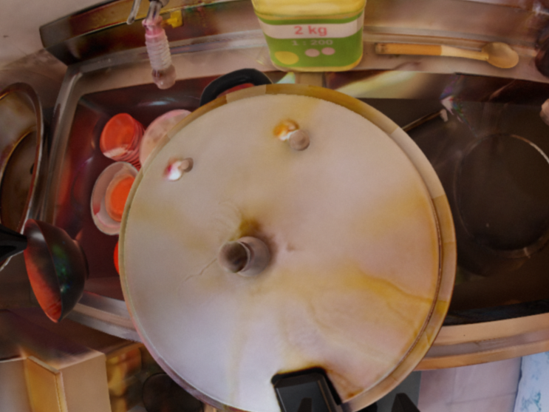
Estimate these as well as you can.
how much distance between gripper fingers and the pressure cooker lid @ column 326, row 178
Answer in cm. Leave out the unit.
16.4
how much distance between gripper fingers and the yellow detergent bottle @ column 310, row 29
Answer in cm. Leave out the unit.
41.8
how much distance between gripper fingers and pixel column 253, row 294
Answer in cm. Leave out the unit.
13.7
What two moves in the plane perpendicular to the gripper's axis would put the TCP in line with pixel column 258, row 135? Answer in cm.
6.0 left, 6.3 up
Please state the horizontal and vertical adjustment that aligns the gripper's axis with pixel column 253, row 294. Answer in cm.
6.0 left, 3.9 down
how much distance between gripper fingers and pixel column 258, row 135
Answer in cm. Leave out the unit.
20.5
